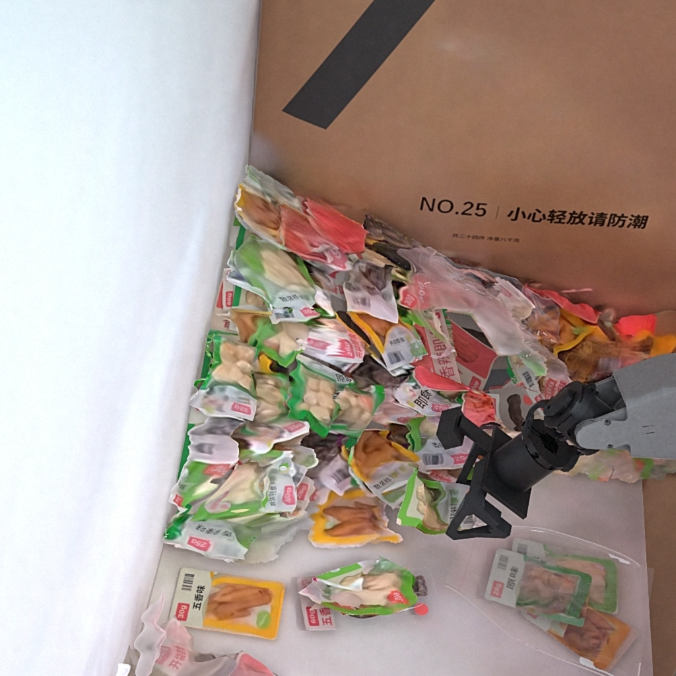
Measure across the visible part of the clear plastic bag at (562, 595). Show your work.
True size ≈ 25.4 cm
Opposite edges: (452, 553), (646, 627)
Apparent size = √((646 − 452)² + (627 − 553)²) = 208 px
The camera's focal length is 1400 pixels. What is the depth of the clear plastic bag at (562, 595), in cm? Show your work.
Distance = focal length × true size / apparent size = 1400 × 25.4 / 208 = 171.0 cm
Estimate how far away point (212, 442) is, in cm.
174.3
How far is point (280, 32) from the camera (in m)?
1.86
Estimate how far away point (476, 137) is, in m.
1.87
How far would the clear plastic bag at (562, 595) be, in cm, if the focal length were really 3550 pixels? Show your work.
Distance = focal length × true size / apparent size = 3550 × 25.4 / 208 = 433.5 cm
